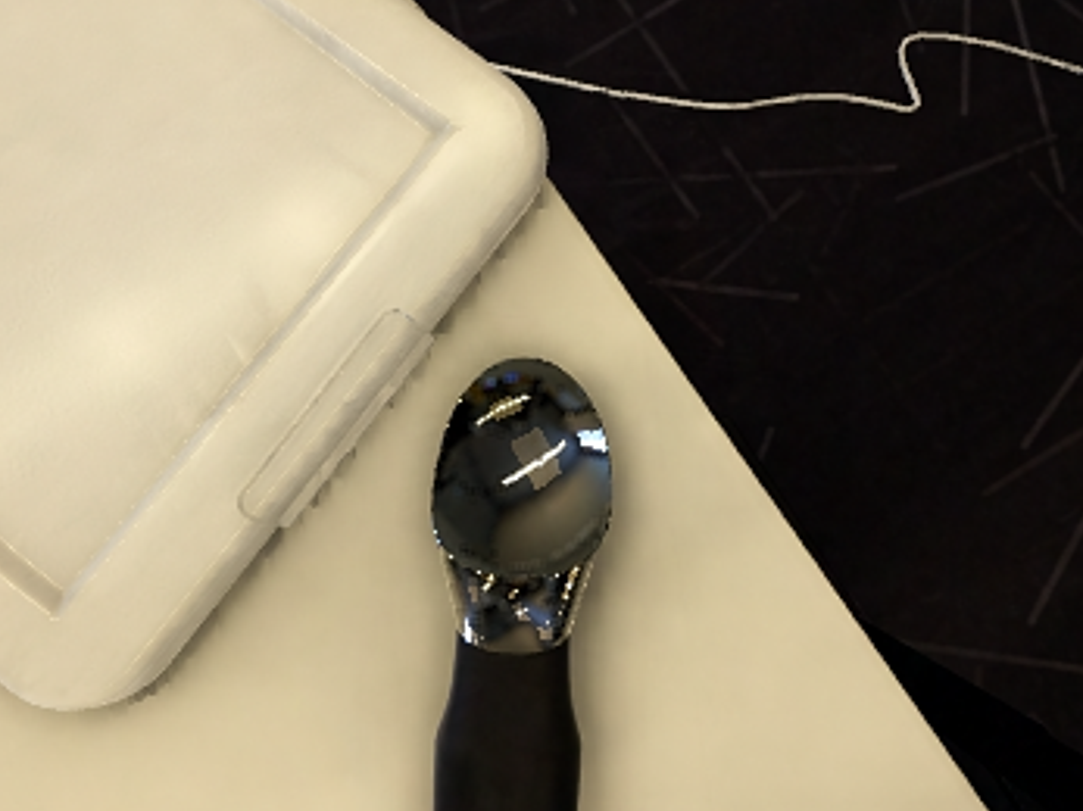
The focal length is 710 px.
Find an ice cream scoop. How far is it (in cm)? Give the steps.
Pixel: (513, 787)
Edge pixels: (433, 761), (580, 761)
Span in pixels = 580 − 433 = 147 px
True span ≈ 3.4 cm
Depth = focal length × true span / span in pixels = 710 × 3.4 / 147 = 16.4 cm
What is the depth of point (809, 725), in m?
0.190
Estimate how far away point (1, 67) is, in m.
0.197
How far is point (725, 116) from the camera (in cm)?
99.2
